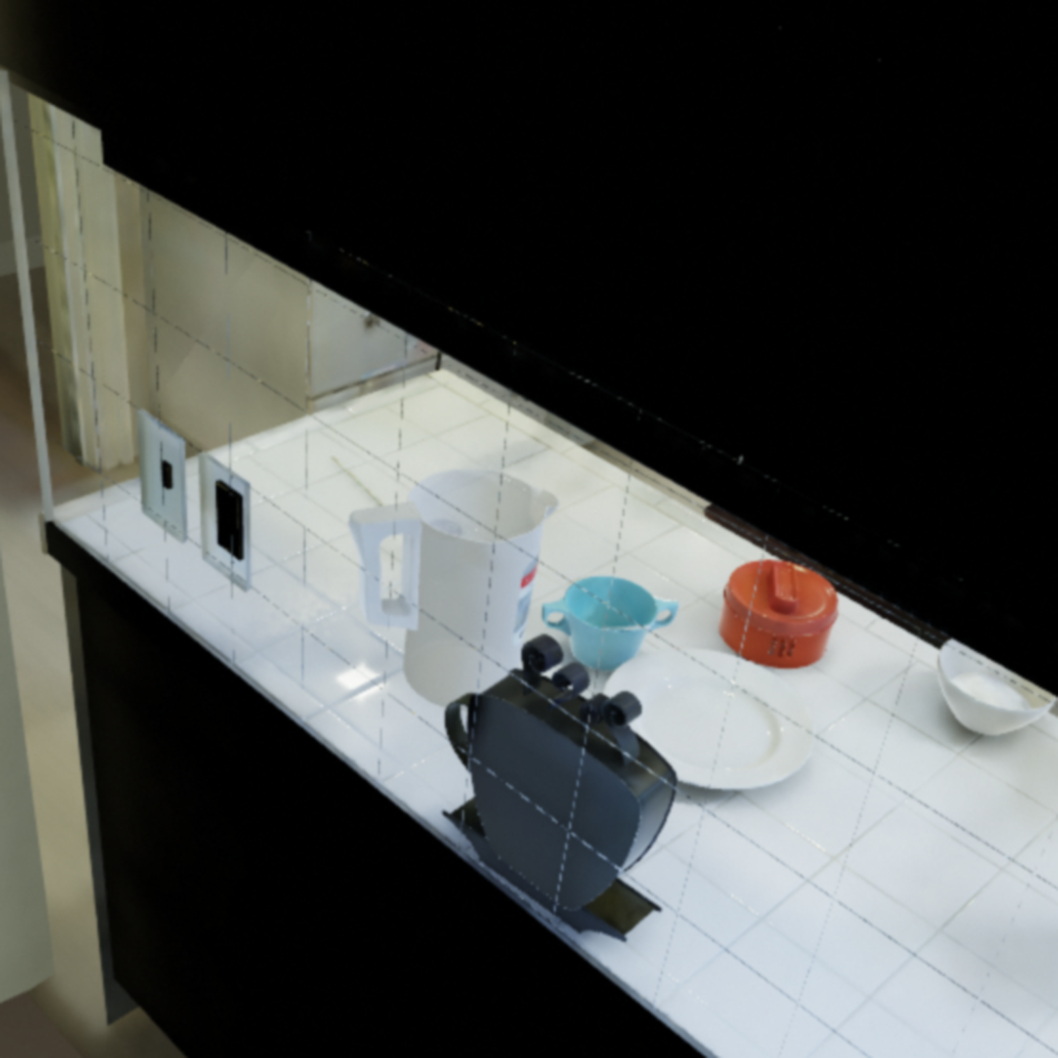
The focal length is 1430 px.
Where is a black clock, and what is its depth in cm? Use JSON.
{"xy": [606, 803], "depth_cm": 110.4}
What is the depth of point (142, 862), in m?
1.876
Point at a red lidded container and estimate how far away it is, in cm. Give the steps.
Position in the image: (810, 608)
Edge pixels: (724, 596), (830, 631)
Size in the image = sqrt((830 - 724)^2 + (631 - 596)^2) = 112 px
Physical size: about 11.8 cm
Depth = focal length * physical size / size in the image = 1430 * 11.8 / 112 = 150.7 cm
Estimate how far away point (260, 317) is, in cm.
298.5
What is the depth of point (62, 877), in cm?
239.6
